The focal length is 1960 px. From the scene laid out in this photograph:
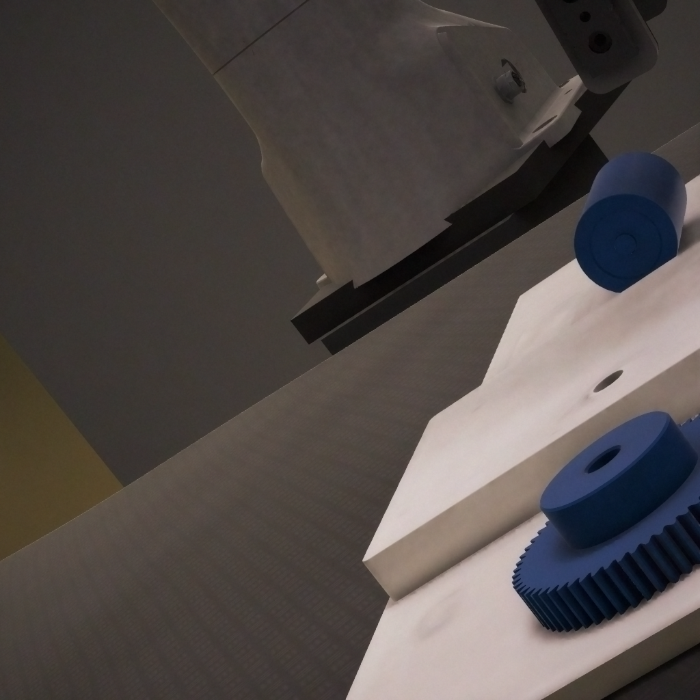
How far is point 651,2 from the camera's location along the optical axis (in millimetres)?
588

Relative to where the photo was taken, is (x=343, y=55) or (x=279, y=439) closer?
(x=279, y=439)

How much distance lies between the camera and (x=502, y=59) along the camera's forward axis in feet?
3.68

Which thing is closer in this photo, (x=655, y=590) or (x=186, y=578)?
(x=655, y=590)

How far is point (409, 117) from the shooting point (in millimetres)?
1044

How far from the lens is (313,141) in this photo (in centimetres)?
105.5

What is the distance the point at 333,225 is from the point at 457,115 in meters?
0.09

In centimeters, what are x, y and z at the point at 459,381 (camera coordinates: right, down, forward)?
(4.1, 1.2, 72.7)

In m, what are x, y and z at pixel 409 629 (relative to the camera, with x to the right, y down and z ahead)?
(0.014, 0.068, 0.475)

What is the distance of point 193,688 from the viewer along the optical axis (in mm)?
596

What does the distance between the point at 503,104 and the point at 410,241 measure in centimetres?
9.9

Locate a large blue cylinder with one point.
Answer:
(653, 206)

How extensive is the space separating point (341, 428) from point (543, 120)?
1.147 feet

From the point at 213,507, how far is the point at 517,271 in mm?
166

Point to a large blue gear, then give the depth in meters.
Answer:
(584, 554), 0.401 meters

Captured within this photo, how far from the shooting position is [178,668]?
631 millimetres

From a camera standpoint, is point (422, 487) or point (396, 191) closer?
point (422, 487)

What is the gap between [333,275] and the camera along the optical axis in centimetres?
110.5

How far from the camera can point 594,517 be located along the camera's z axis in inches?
15.67
